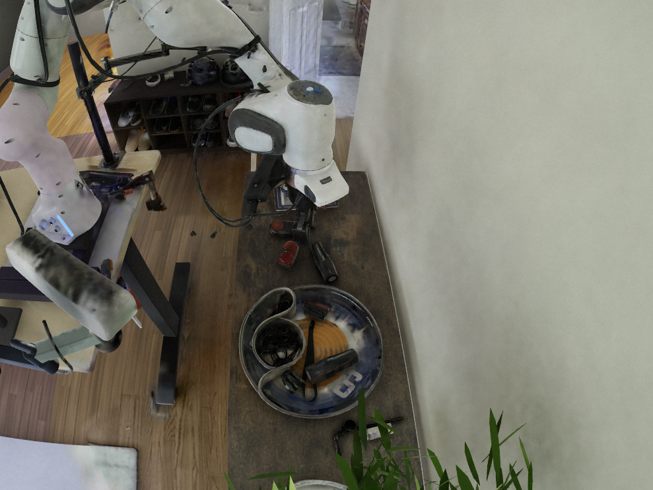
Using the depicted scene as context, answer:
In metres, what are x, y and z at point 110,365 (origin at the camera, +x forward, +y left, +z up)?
(1.306, 0.968, -0.539)

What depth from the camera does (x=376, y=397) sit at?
64.0 cm

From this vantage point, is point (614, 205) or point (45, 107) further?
point (45, 107)

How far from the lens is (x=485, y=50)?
14.57 inches

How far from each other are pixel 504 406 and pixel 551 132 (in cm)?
31.0

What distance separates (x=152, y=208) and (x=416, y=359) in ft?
2.759

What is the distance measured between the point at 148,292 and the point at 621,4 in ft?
4.150

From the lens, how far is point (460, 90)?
17.79 inches

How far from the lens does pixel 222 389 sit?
131.8 centimetres

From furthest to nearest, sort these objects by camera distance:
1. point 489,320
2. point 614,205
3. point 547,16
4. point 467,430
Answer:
point 467,430, point 489,320, point 547,16, point 614,205

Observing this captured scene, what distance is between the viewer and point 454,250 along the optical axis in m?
0.505

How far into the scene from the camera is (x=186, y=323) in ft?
4.853

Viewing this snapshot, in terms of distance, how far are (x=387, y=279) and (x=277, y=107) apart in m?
0.477

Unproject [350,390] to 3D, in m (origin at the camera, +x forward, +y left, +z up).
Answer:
(0.623, -0.045, -0.274)

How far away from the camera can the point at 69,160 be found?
0.635 m

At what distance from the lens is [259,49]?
0.537 meters

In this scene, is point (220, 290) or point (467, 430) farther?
point (220, 290)
